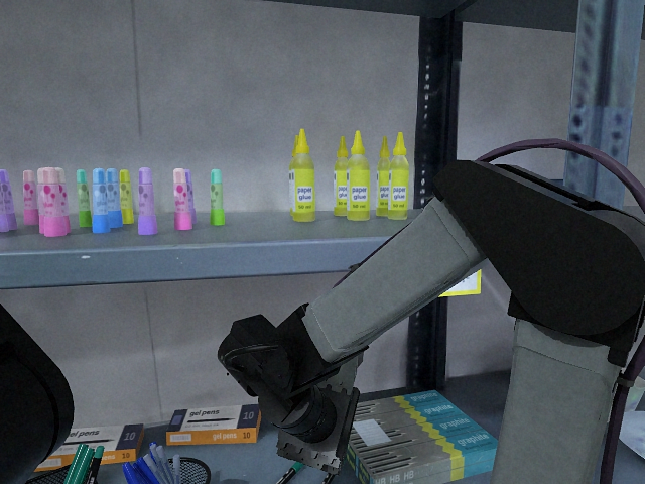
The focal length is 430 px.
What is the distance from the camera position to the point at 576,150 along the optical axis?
9.86 inches

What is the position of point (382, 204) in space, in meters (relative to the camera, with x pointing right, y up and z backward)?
(0.098, 0.062, -0.698)

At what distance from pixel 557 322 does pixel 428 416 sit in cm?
58.5

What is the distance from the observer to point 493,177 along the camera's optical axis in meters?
0.244

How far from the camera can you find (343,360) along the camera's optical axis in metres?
0.384

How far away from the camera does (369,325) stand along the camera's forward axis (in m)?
0.343

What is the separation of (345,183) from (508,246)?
1.549ft

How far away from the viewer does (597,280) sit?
215 mm

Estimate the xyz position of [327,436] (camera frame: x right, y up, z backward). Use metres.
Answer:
(0.005, -0.224, -0.492)

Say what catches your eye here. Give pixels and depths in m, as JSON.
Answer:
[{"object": "blue glue tube", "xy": [99, 215], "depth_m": 0.486}, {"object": "pink glue tube", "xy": [57, 221], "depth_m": 0.458}, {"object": "green-capped black pen", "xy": [89, 480], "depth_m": 0.491}, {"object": "orange white pen box", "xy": [211, 420], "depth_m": 0.763}, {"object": "round black mesh pen holder", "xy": [201, 464], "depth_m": 0.534}, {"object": "yellow glue bottle", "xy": [301, 206], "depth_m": 0.605}]

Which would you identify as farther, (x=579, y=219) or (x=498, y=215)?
(x=498, y=215)

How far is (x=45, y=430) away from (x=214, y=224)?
1.280 feet

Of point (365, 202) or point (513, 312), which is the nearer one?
point (513, 312)

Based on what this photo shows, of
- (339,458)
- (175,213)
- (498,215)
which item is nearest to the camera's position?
(498,215)

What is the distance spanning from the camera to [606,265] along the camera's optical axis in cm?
21.2

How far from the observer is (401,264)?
0.317 meters

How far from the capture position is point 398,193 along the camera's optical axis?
639 millimetres

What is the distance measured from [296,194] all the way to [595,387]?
1.444ft
